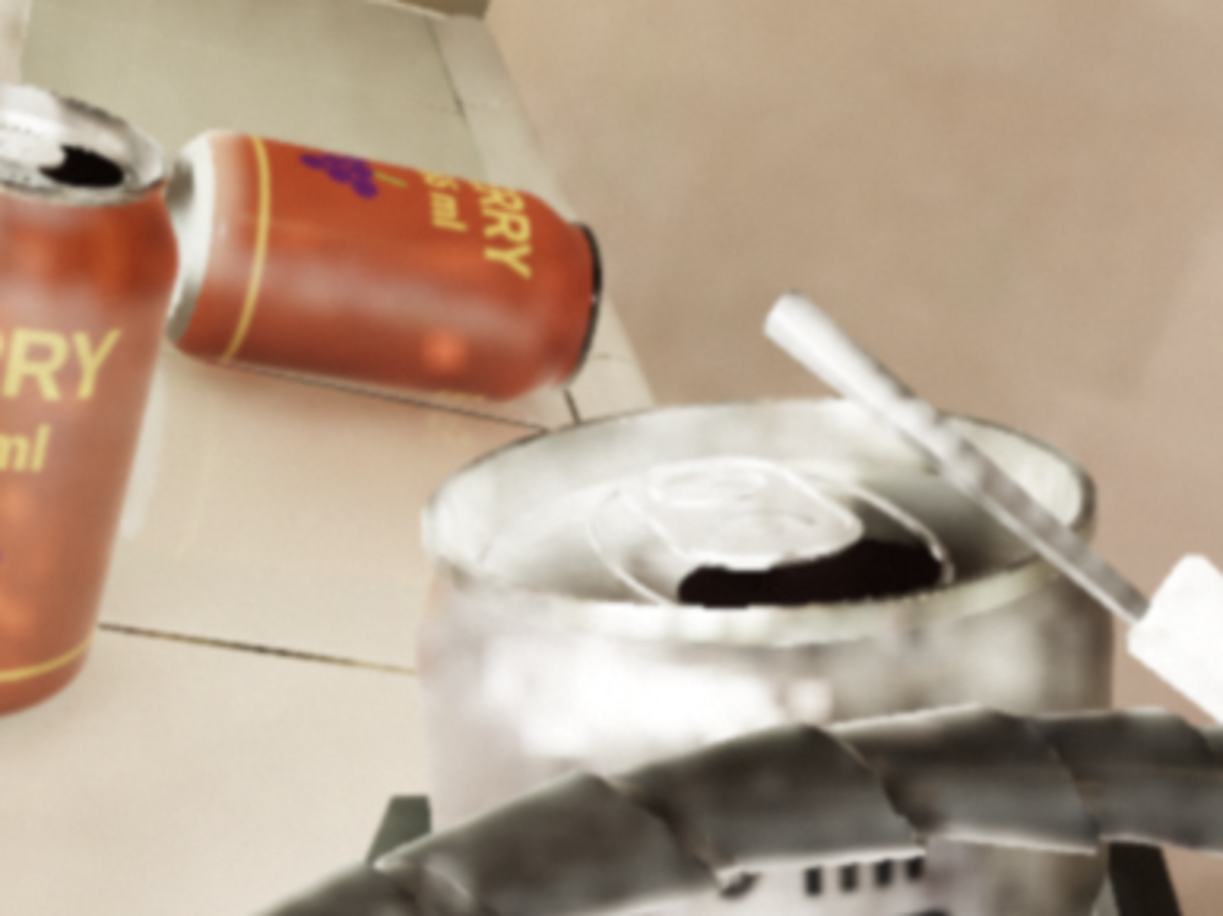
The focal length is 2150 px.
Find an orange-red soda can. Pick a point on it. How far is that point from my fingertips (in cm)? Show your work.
Where the fingertips would meet: pixel (781, 871), depth ~ 20.2 cm
Orange-red soda can: pixel (495, 270), depth ~ 63.3 cm
Forward = object depth - fingertip depth = 63.3 - 20.2 = 43.1 cm
Right of the fingertips ~ -9.7 cm
Down from the fingertips ~ -12.3 cm
Total distance = sqrt(forward**2 + right**2 + down**2) = sqrt(43.1**2 + (-9.7)**2 + (-12.3)**2) = 45.9 cm
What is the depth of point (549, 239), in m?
0.645
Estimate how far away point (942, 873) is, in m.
0.158
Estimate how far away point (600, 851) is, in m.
0.127
